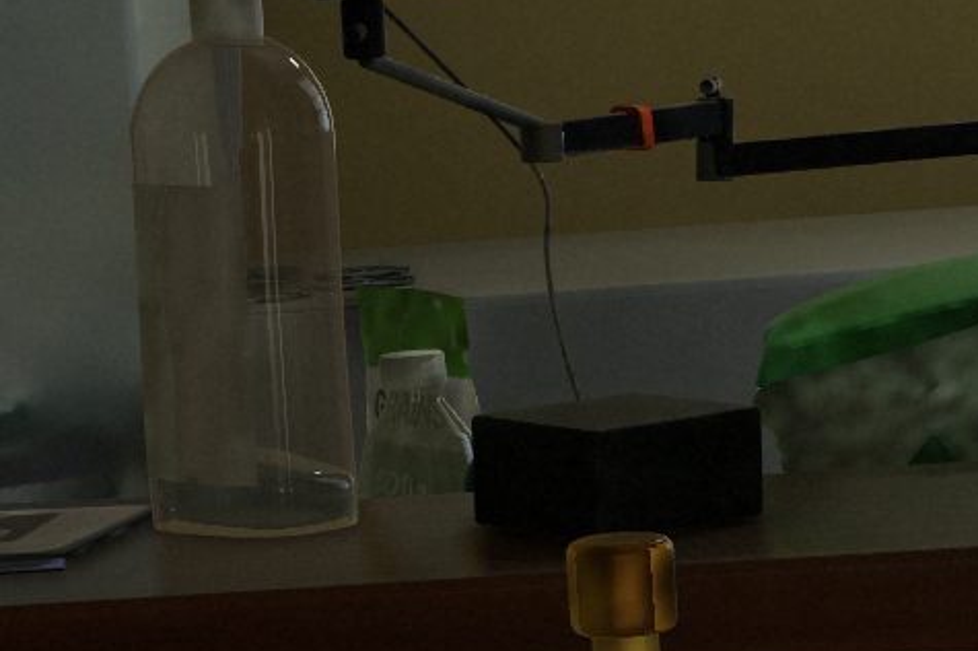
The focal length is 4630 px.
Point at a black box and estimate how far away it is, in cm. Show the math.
Position in the image: (585, 446)
Edges: (465, 476), (761, 452)
Size in pixels = sqrt((761 - 465)^2 + (476 - 452)^2) = 297 px
Actual size: about 12.3 cm
Distance from the camera = focal length * actual size / size in pixels = 4630 * 12.3 / 297 = 191.7 cm
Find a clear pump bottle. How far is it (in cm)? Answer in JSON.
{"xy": [248, 242], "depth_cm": 189.6}
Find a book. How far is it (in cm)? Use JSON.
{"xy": [95, 524], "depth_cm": 196.2}
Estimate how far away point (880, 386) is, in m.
2.056
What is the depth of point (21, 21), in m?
4.100
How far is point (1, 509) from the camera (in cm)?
203.1
